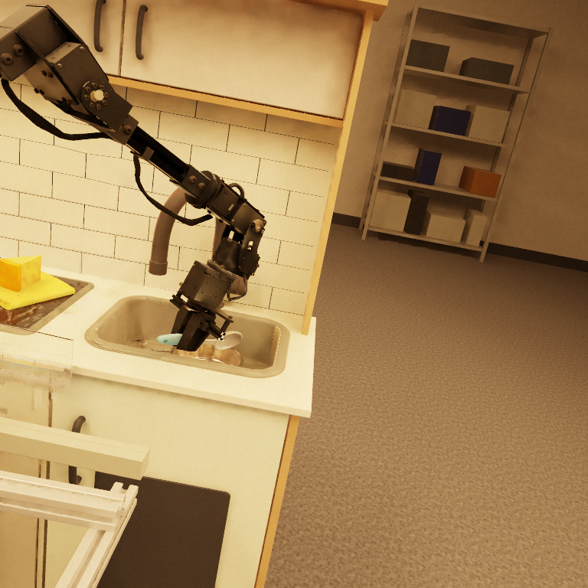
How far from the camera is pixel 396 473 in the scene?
158.7cm

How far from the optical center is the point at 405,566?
4.125ft

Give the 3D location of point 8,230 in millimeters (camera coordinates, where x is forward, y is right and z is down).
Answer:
(833, -434, -97)

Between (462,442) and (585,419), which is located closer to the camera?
(462,442)

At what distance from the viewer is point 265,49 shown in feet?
2.263

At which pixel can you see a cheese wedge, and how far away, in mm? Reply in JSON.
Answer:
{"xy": [21, 271], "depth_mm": 701}

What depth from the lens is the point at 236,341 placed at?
0.738 meters

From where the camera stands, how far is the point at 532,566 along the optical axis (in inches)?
52.50

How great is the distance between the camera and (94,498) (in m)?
0.413

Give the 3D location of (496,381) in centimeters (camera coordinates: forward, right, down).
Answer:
(232.8, 86.2, 37.3)

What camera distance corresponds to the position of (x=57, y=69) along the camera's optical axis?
0.409m

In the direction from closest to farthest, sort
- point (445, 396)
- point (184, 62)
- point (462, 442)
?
point (184, 62) → point (462, 442) → point (445, 396)

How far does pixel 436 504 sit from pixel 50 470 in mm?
1140

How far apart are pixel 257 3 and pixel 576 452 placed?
182.3 cm

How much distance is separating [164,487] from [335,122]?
499mm

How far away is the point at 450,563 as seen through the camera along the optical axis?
4.246 feet

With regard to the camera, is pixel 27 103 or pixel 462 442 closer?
pixel 27 103

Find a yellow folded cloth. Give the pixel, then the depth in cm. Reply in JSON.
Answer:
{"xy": [57, 290], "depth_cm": 73.9}

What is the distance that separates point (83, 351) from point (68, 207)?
11.60 inches
